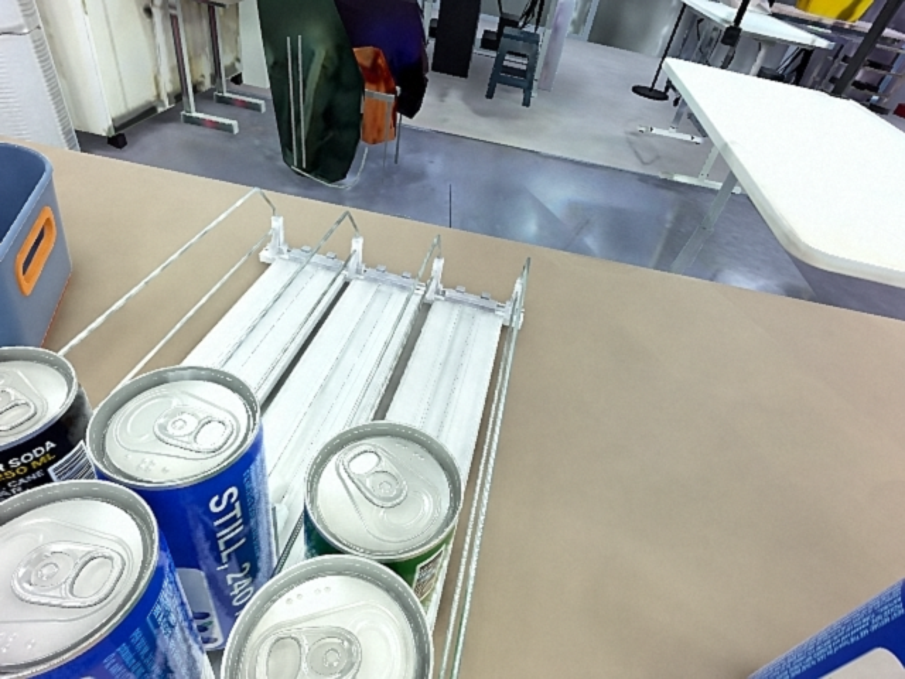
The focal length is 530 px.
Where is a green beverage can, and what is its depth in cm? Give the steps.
Pixel: (396, 485)
Edges: (304, 480), (453, 531)
Apparent size = sqrt((453 - 304)^2 + (531 - 480)^2) = 157 px
Physical size ≈ 5.0 cm
Depth = focal length * physical size / apparent size = 530 * 5.0 / 157 = 16.9 cm
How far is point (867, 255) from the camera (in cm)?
70.5
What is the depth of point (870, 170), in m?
1.02
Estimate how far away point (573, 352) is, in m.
0.47
